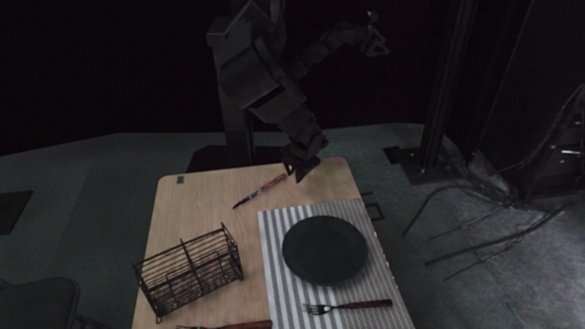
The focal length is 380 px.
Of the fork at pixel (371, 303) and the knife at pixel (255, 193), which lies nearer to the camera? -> The fork is closer to the camera.
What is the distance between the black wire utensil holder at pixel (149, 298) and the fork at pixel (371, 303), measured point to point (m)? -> Around 0.47 m.
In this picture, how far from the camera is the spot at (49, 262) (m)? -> Approximately 1.69 m.
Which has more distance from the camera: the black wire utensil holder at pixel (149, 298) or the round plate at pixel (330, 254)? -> That's the round plate.
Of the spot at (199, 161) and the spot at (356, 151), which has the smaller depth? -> The spot at (199, 161) is nearer the lens.
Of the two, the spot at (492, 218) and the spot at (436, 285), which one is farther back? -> The spot at (492, 218), I'd say.
